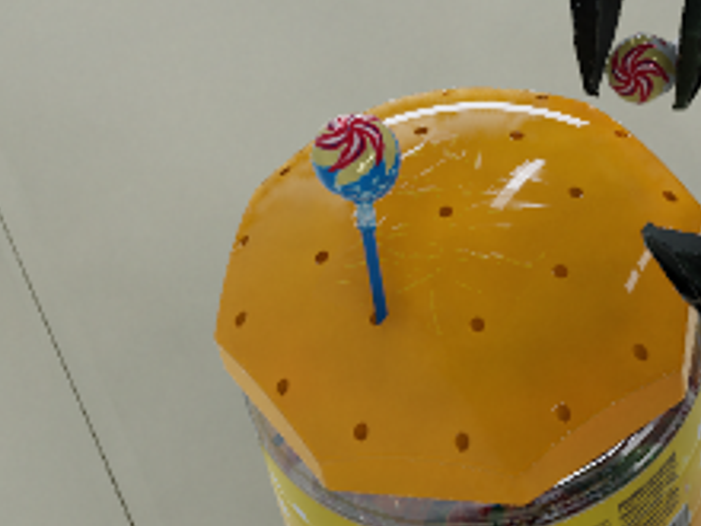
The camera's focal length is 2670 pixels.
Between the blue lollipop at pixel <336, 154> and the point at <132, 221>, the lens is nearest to the blue lollipop at pixel <336, 154>.
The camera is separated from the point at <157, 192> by 110.9 cm.
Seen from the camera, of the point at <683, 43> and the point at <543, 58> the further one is the point at <543, 58>.
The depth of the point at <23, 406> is 105.1 cm.
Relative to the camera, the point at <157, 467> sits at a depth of 102.3 cm.
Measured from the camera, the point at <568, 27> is 113.0 cm away.
